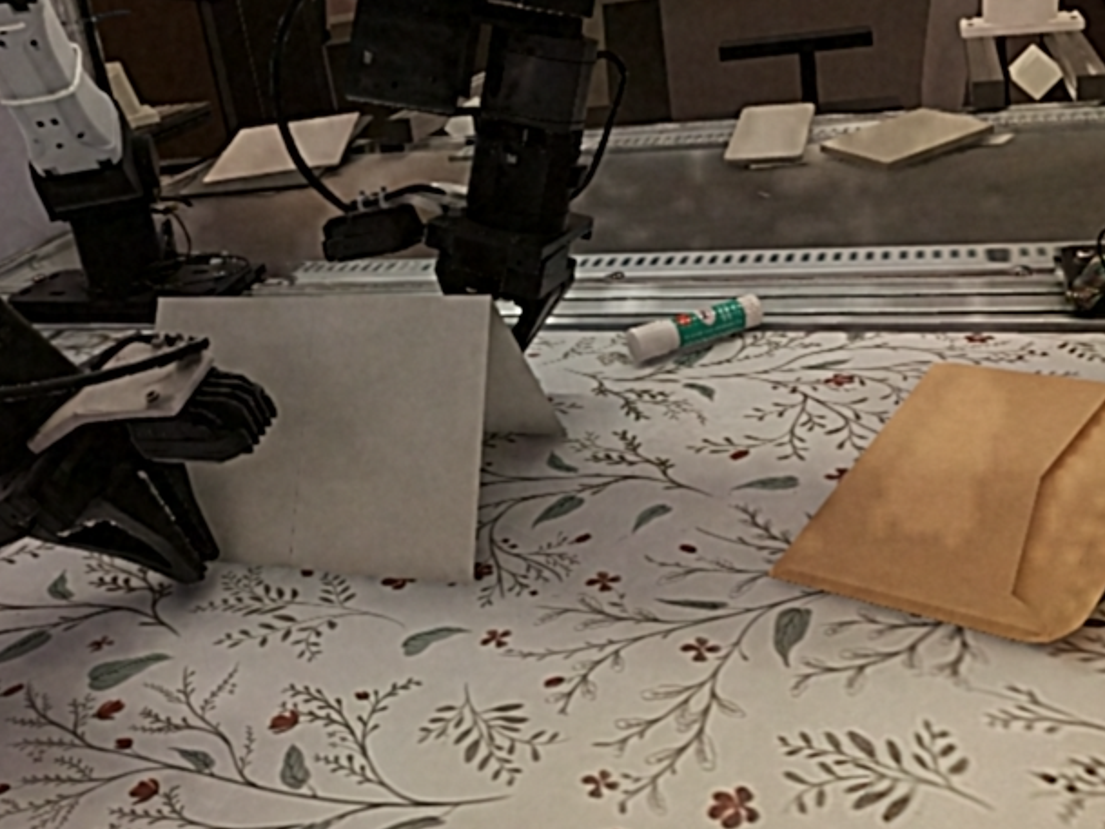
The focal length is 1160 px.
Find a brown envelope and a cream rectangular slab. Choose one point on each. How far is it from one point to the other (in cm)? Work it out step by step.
Brown envelope: pixel (1002, 476), depth ≈ 52.3 cm
Cream rectangular slab: pixel (759, 140), depth ≈ 111.8 cm
Offset across the image ≈ 21.4 cm
Depth offset = 111.8 − 52.3 = 59.5 cm
Total distance = √(offset across the image² + depth offset²) = √(21.4² + 59.5²) = 63.2 cm
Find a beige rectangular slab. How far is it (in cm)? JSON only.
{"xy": [906, 144], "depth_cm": 104.0}
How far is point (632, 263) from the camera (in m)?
0.866
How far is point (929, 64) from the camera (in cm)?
186.8
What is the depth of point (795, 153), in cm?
107.2
